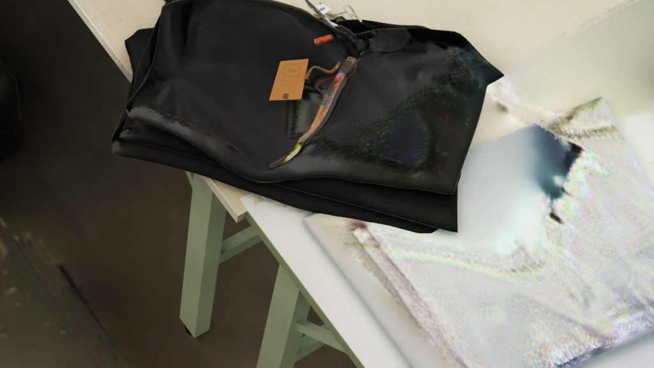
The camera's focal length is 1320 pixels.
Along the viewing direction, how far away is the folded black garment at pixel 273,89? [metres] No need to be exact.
2.3
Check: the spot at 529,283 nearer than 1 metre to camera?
nope
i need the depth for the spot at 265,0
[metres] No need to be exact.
2.5
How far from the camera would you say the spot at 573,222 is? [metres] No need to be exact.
2.4
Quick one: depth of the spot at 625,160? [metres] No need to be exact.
2.4
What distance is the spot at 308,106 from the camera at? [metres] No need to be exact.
2.4
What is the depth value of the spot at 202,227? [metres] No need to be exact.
2.6
